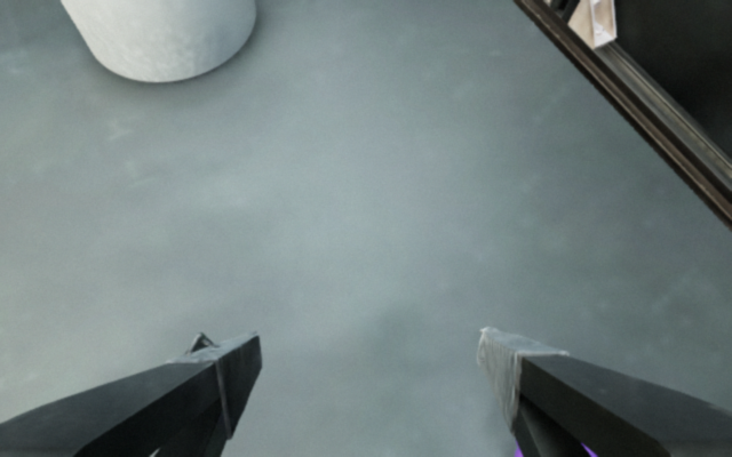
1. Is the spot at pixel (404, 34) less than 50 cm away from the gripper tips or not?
yes
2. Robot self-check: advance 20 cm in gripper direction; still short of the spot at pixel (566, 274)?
no
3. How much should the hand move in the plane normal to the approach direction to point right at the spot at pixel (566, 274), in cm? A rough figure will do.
right: 12 cm; down: 4 cm
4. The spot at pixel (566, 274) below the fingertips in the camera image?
no
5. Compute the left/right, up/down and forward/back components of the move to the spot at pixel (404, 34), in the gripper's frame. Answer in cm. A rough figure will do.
right: 3 cm; up: 10 cm; forward: 24 cm
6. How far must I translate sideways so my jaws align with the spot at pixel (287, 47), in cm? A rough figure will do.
left: 6 cm
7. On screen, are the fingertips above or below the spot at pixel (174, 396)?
above
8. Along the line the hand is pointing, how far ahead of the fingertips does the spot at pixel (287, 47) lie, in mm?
226 mm
